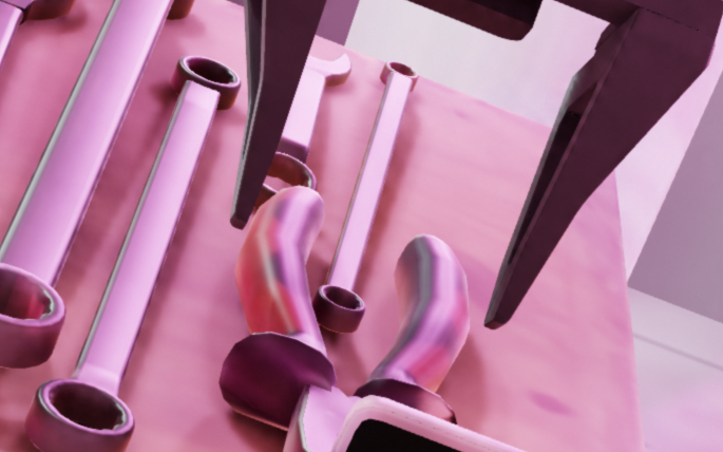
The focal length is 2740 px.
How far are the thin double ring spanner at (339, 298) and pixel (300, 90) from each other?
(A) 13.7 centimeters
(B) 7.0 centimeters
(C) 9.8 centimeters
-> (A) 13.7 centimeters
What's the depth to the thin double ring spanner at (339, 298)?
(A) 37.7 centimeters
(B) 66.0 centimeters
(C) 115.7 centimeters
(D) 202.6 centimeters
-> (B) 66.0 centimeters
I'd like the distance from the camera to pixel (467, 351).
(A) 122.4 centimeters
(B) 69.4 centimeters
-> (B) 69.4 centimeters
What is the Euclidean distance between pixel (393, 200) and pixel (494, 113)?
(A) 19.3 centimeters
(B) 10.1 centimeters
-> (B) 10.1 centimeters
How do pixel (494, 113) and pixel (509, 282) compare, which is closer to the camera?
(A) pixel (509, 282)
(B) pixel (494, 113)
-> (A) pixel (509, 282)
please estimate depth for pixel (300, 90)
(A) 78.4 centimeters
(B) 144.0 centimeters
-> (A) 78.4 centimeters
